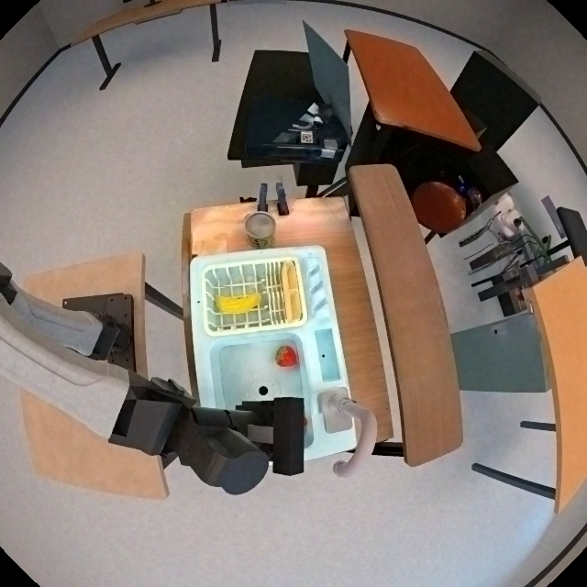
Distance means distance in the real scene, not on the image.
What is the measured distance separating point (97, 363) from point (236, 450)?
0.528 ft

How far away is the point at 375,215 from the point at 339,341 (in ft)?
0.891

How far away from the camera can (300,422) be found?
0.277 metres

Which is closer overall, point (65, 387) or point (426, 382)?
point (65, 387)

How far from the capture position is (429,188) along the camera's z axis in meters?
1.064

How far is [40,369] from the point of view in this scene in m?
0.147

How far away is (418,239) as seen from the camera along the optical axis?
518 millimetres

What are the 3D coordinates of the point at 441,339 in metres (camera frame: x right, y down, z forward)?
(0.291, 0.091, 0.465)

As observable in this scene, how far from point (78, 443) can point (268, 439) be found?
1.863 ft

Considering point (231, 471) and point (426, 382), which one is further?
point (426, 382)

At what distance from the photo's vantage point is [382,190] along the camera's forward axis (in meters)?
0.544

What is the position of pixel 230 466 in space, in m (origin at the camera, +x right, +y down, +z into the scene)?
(-0.056, 0.155, 0.200)

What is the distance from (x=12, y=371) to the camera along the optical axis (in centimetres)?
12.9

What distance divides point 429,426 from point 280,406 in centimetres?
33.0

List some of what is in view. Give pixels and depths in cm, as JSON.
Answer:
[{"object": "gray faucet spout", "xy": [367, 439], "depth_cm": 25.2}, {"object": "stool", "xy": [439, 212], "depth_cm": 103.2}, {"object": "yellow banana", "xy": [234, 307], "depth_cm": 47.8}, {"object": "light blue toy sink", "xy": [228, 365], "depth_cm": 48.8}, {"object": "yellow dish rack", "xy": [288, 269], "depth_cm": 51.0}]

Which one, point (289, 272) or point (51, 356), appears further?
point (289, 272)

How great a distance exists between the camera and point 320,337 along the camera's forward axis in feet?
1.631

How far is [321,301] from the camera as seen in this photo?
47.6 centimetres
